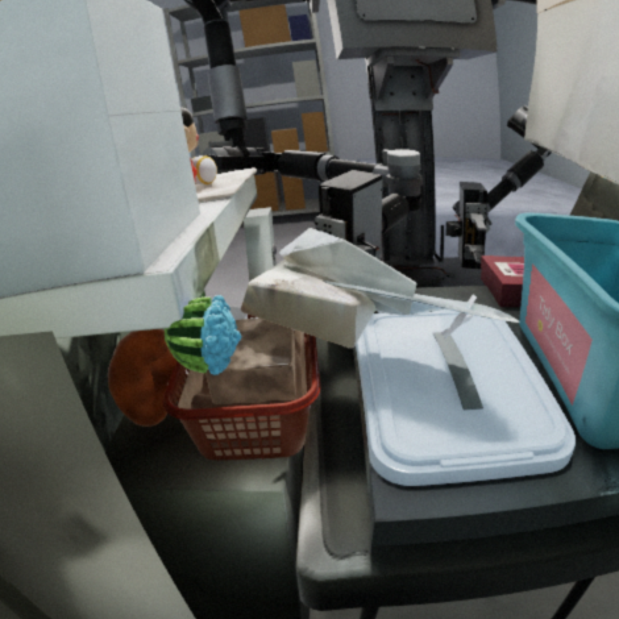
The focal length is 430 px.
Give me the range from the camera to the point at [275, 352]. 40.5 cm.
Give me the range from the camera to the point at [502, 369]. 42.0 cm.
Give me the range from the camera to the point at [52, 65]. 17.3 cm.
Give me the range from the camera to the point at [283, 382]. 39.2 cm.
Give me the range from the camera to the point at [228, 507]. 38.0 cm.
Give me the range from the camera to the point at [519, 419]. 35.3 cm.
